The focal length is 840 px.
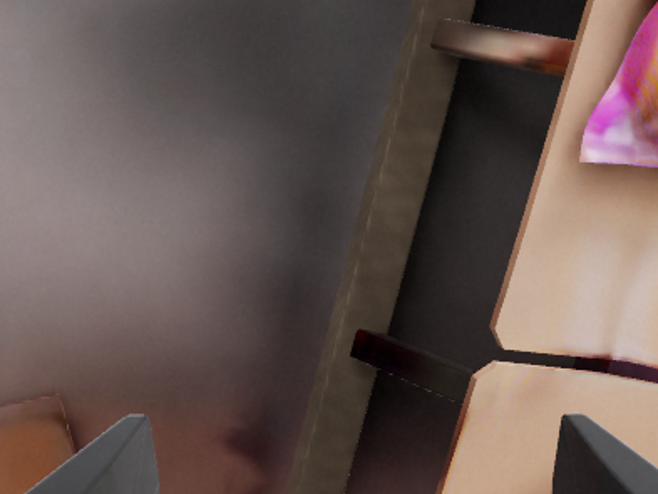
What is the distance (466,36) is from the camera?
2.216 feet

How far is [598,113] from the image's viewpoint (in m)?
0.229

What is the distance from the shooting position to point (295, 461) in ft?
2.502

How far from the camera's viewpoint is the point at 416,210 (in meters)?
0.717

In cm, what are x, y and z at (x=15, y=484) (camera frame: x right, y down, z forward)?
(-26.7, 20.3, 71.8)

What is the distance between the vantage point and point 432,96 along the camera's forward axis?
0.704 m

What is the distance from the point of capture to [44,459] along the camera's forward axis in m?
0.720

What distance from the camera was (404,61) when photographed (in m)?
0.710

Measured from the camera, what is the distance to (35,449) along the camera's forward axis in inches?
28.23

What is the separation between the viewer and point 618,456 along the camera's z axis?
9.2 cm
